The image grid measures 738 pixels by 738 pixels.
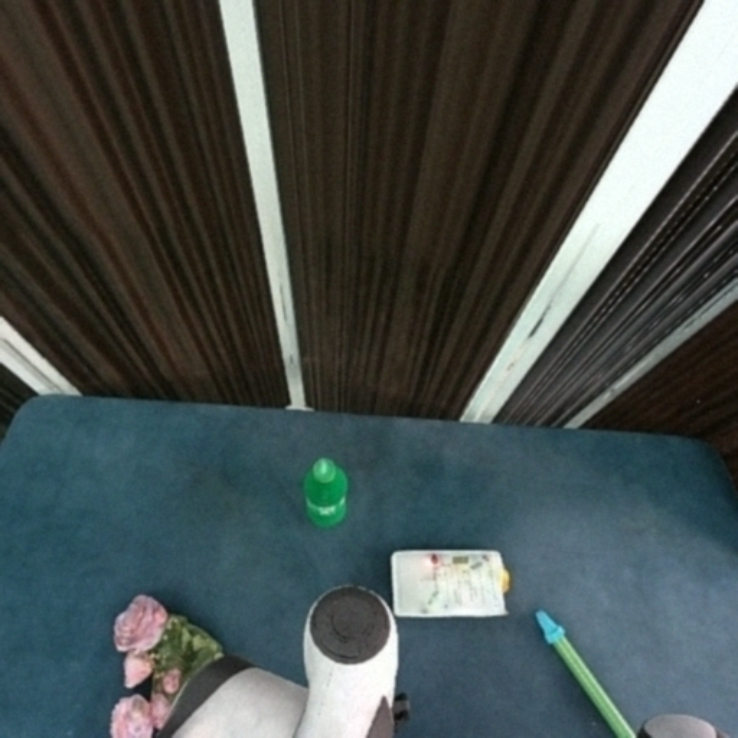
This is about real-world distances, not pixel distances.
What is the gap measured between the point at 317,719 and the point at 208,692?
0.094 m

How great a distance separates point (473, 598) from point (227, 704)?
447 millimetres

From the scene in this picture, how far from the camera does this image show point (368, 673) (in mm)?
365

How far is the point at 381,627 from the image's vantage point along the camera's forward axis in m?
0.387

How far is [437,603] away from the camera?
704mm

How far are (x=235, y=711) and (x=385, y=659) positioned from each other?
0.124 m

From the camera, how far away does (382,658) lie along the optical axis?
0.374 m

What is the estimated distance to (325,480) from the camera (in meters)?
0.617

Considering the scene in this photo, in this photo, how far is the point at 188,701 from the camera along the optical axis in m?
0.365

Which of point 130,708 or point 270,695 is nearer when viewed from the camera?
point 270,695

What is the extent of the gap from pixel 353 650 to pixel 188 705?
136 mm

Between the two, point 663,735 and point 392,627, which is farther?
point 663,735

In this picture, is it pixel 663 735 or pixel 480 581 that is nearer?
pixel 663 735

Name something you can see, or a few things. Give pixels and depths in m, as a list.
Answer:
- green plastic bottle (322, 500): 0.658 m

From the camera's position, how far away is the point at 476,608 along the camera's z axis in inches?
27.70

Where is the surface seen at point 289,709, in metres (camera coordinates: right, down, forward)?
(-0.064, 0.273, 0.369)

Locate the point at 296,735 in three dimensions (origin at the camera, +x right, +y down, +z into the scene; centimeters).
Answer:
(-5.6, 28.2, 35.3)

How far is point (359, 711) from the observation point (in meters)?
0.359
